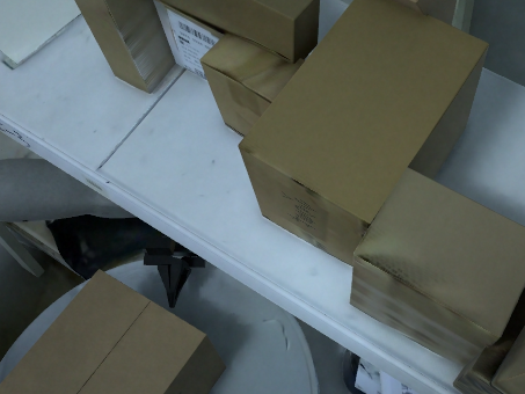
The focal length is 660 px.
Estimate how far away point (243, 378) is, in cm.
118.3
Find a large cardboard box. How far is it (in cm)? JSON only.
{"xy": [307, 175], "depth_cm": 63.2}
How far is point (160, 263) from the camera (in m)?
1.18
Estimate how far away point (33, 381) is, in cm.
101.4
